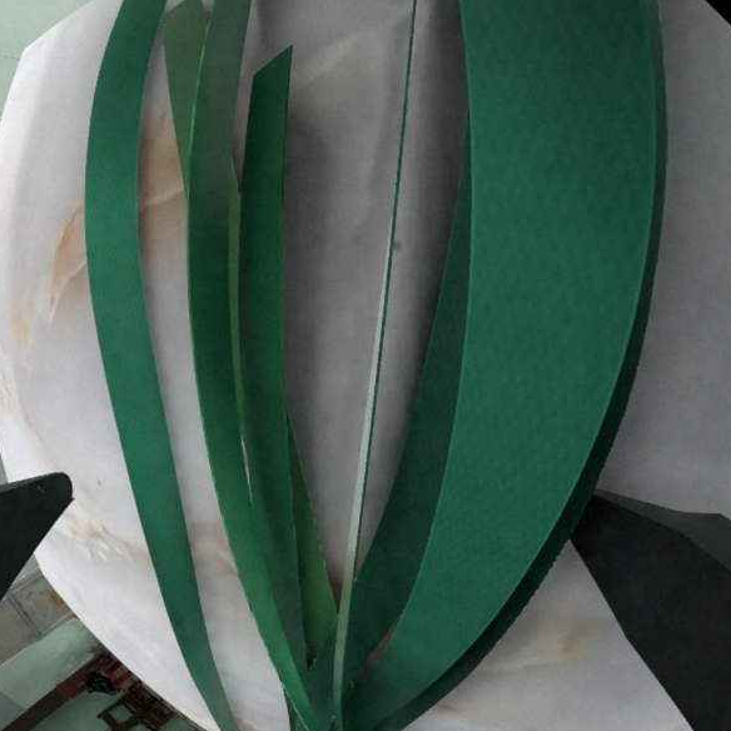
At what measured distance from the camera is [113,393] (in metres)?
0.088

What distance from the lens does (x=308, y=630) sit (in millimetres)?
100

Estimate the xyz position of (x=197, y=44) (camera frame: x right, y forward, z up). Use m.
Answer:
(-0.043, 0.064, 0.089)

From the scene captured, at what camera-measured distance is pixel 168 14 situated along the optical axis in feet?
0.207

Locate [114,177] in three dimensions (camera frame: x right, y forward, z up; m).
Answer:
(-0.070, 0.077, 0.055)

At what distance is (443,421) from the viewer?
0.069 metres

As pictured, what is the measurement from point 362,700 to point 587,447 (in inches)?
5.22

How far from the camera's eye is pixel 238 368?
8.3 centimetres

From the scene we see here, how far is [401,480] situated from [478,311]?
5.0cm

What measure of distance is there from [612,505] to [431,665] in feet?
0.185

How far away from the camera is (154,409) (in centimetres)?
9.6

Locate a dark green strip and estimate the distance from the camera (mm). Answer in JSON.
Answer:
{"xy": [281, 521], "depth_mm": 83}

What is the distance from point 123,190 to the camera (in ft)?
0.262

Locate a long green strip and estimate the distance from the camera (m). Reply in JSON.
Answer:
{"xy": [242, 522], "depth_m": 0.076}

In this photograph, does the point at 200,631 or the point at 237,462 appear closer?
the point at 237,462

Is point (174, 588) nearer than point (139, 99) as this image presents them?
No

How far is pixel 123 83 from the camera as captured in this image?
70 mm

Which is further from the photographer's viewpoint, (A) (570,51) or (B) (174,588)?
(B) (174,588)

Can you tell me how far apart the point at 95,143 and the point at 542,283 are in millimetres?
117
